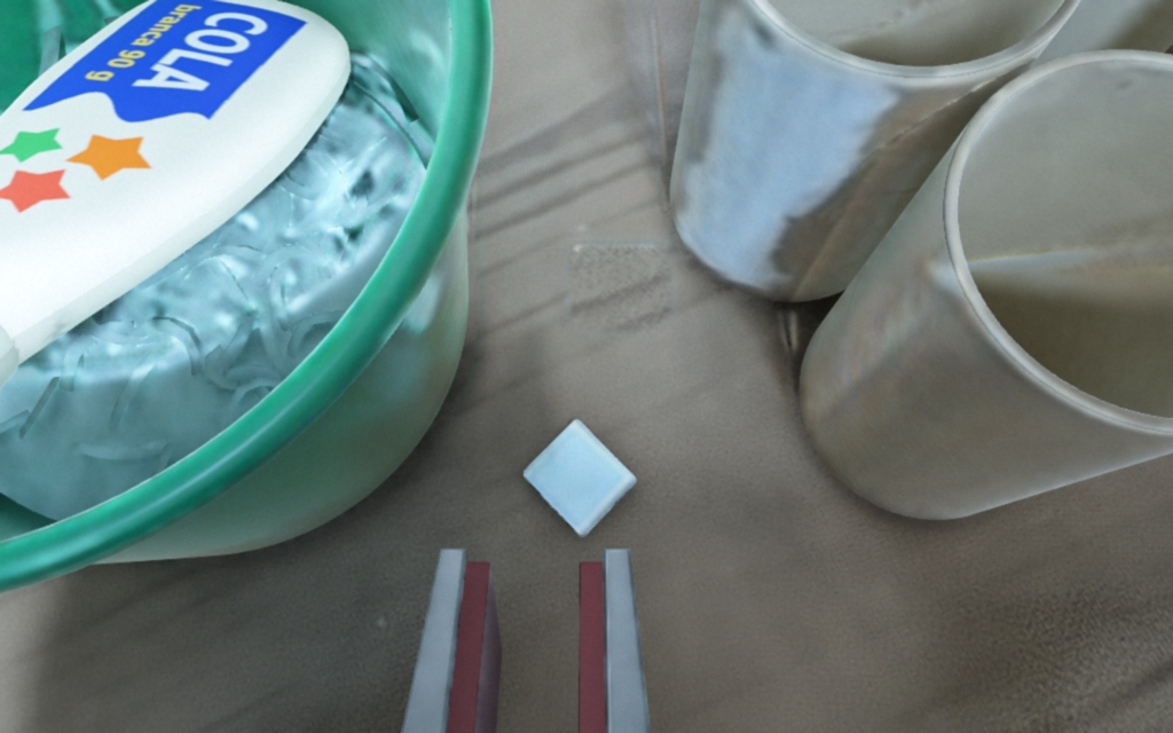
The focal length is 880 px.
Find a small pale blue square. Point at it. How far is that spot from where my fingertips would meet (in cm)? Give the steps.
Where the fingertips would meet: pixel (538, 607), depth ≈ 12.1 cm
Small pale blue square: pixel (563, 480), depth ≈ 21.2 cm
Ahead = object depth − fingertip depth = 21.2 − 12.1 = 9.1 cm
Right of the fingertips ≈ 0.1 cm
Down from the fingertips ≈ -0.6 cm
Straight-line distance = √(ahead² + right² + down²) = √(9.1² + 0.1² + (-0.6)²) = 9.1 cm
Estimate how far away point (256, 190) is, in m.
0.175
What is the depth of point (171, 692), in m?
0.202
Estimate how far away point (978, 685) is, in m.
0.201
